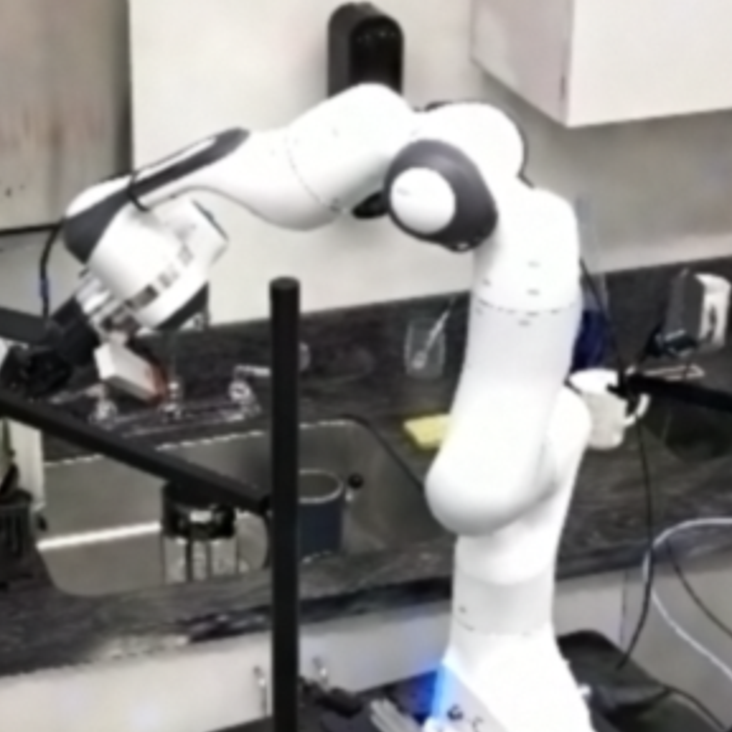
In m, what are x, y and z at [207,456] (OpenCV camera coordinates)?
(-0.225, 0.128, 3.126)

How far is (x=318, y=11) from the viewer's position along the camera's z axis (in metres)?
3.070

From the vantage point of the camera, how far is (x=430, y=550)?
110.70 inches

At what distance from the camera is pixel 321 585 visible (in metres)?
2.725

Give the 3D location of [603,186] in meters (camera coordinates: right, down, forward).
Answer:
(0.353, -0.266, 3.342)

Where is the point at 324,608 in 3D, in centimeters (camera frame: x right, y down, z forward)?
(-5.1, 29.9, 271.2)

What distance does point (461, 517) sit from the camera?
2.299 m

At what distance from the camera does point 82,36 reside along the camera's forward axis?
8.982 ft

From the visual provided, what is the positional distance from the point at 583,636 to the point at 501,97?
84.5 centimetres

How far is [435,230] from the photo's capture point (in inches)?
86.99

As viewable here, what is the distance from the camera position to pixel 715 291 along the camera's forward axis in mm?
3405

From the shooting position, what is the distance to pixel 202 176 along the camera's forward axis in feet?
7.714

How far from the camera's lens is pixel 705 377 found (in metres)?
3.302
